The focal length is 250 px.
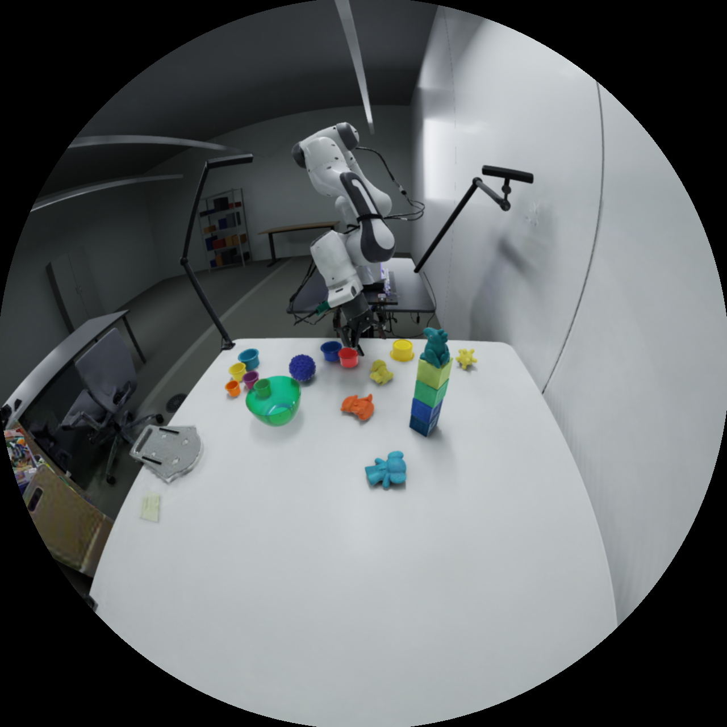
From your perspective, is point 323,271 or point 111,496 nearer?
point 323,271

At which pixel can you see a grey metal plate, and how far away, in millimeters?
(164,458), 506 millimeters

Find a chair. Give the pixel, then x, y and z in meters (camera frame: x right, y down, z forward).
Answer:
(104, 388), at (-1.500, 0.143, 0.902)

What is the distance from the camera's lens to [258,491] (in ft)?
1.583

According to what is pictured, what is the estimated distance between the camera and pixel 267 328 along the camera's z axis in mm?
2408

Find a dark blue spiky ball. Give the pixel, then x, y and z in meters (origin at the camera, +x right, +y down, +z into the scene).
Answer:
(300, 372), at (-0.189, 0.026, 0.737)

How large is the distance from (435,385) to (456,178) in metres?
1.769

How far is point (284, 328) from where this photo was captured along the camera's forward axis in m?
2.386

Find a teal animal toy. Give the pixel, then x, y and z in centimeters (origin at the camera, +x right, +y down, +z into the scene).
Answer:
(435, 347), at (13.8, -3.0, 46.7)

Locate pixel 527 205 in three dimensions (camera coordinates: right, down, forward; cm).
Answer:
(60.4, -58.3, 66.4)

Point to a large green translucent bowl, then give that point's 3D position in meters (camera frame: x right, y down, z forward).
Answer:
[270,404], at (-0.268, 0.119, 0.689)

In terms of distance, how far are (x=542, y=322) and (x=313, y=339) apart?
85.3 centimetres

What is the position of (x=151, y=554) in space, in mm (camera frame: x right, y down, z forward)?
(-478, 431, 303)

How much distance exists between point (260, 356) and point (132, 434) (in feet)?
4.838

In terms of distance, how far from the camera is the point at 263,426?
0.637 m

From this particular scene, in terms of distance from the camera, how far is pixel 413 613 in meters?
0.275

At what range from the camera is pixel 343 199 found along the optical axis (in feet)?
2.835

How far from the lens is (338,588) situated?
1.057ft

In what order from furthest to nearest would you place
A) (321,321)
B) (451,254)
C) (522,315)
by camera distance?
(321,321) → (451,254) → (522,315)

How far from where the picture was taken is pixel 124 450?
1.140m

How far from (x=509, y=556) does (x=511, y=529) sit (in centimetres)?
6.3

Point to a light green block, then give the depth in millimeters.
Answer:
[425, 370], 505 millimeters

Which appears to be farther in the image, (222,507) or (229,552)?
(222,507)
